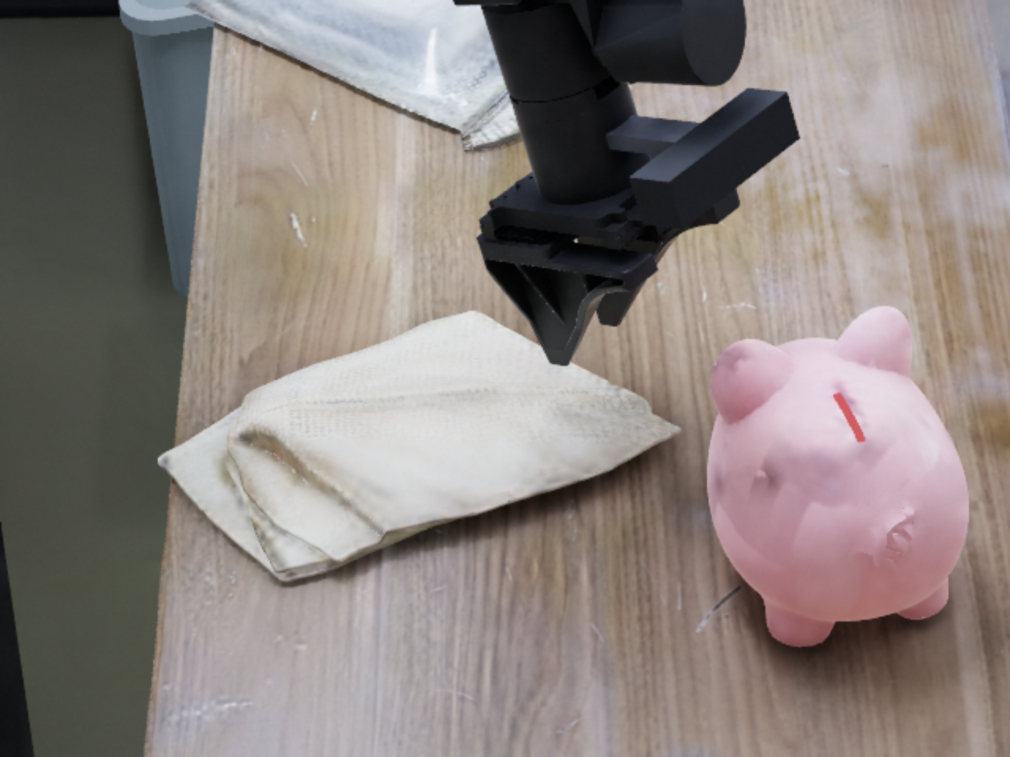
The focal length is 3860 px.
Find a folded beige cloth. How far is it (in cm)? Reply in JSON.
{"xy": [354, 428], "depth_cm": 192.1}
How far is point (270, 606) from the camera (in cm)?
186.7
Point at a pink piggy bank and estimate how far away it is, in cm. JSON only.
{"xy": [805, 488], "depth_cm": 178.4}
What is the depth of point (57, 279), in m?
3.387
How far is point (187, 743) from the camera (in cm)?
180.0
